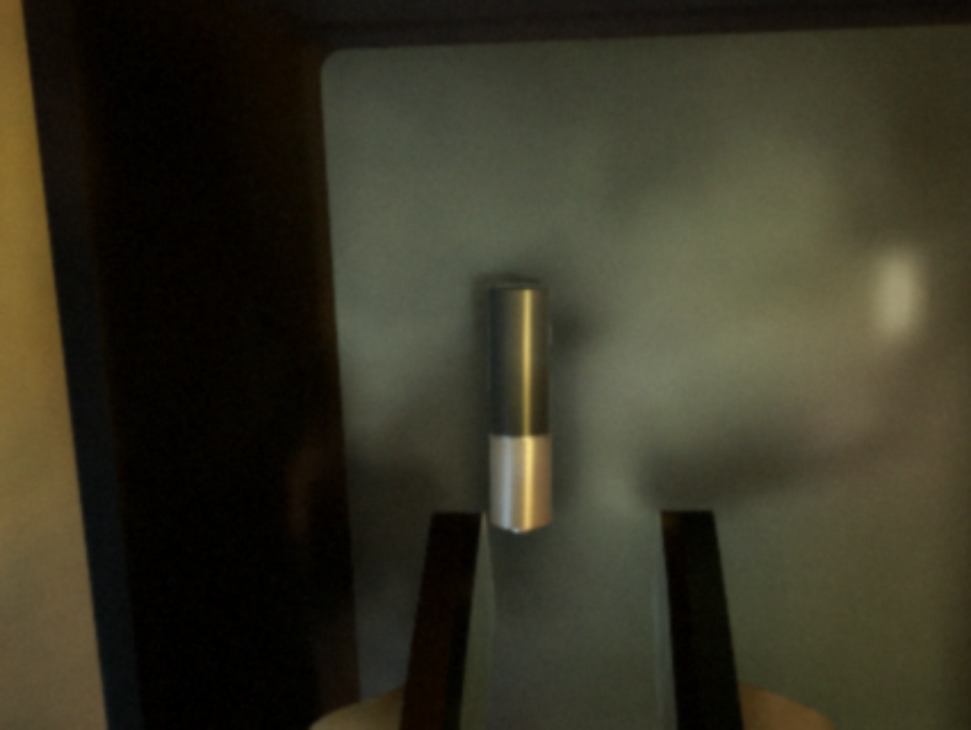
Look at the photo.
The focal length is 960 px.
**how long is the small battery
1: 4.4 cm 2: 2.3 cm**
1: 4.4 cm

**How far is the small battery from me, looking through this camera?
1: 16.6 cm 2: 75.6 cm 3: 35.5 cm**
1: 16.6 cm

**Can I get the width of the small battery?**
1.0 cm

